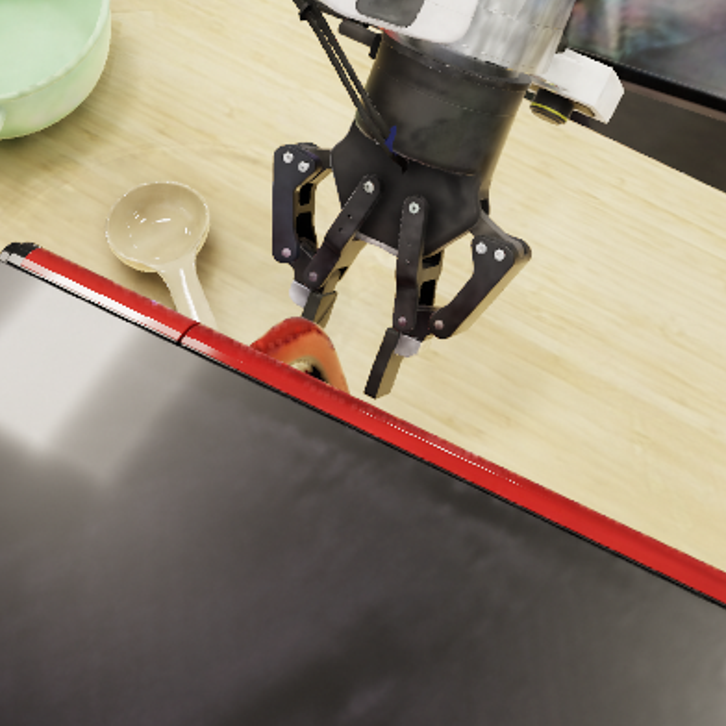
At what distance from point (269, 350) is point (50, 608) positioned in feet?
0.518

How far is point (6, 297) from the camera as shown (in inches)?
41.98

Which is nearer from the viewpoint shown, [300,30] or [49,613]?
[49,613]

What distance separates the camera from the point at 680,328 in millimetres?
1370

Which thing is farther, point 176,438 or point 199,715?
point 176,438

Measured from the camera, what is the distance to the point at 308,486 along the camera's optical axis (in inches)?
39.22

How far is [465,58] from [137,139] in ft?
1.430

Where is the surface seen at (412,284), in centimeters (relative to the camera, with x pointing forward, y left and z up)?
(113.7, -2.4, 3.9)

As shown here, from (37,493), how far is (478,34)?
296mm

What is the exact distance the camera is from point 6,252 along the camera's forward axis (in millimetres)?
1083

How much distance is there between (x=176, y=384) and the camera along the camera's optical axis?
1.031 metres

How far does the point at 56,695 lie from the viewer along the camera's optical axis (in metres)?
0.956

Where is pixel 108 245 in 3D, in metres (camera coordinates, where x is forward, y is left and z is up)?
(1.440, 0.159, 0.074)

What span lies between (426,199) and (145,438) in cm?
20.5

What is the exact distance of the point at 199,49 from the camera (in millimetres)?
1523

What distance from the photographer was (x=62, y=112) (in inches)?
58.44
